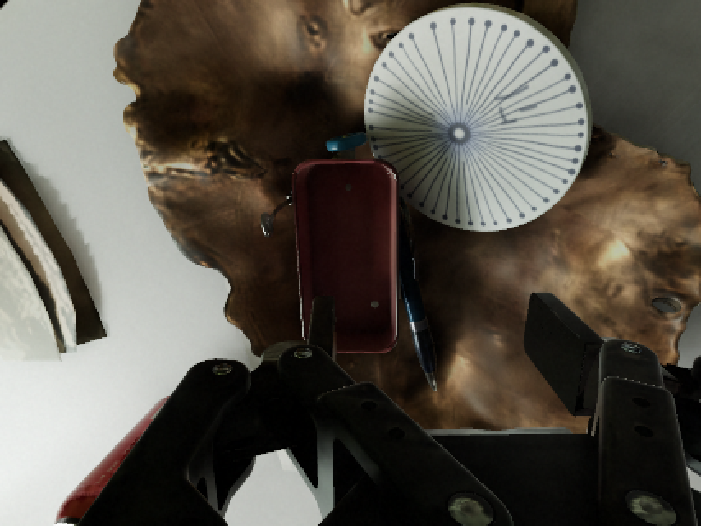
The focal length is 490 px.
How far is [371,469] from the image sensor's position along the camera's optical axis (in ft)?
0.265

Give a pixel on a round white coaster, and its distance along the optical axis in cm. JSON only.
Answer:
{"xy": [494, 125], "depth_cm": 21.4}

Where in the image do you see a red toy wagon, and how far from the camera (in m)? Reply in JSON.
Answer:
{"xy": [343, 189], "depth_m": 0.247}

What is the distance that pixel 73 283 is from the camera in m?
0.377

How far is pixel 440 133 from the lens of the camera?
9.03 inches

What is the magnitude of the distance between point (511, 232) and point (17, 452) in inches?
20.63

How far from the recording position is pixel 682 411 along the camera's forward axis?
114 millimetres

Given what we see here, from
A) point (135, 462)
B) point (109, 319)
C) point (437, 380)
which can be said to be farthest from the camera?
point (109, 319)

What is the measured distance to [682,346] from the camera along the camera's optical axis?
0.274 meters

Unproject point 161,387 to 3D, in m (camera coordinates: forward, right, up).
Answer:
(0.398, -0.153, -0.101)

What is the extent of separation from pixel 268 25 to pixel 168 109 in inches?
2.55

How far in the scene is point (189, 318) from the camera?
1.185 ft

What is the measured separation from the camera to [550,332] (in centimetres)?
14.7

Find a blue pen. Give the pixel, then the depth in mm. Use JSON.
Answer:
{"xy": [422, 347], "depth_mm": 286}

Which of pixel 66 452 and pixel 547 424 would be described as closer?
pixel 547 424

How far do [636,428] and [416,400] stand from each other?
22.8 centimetres

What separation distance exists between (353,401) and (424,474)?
0.83 inches

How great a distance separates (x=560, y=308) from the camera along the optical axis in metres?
0.147

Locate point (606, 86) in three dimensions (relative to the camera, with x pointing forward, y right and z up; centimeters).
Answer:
(23.6, 12.1, 8.3)

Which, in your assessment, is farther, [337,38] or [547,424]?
[547,424]
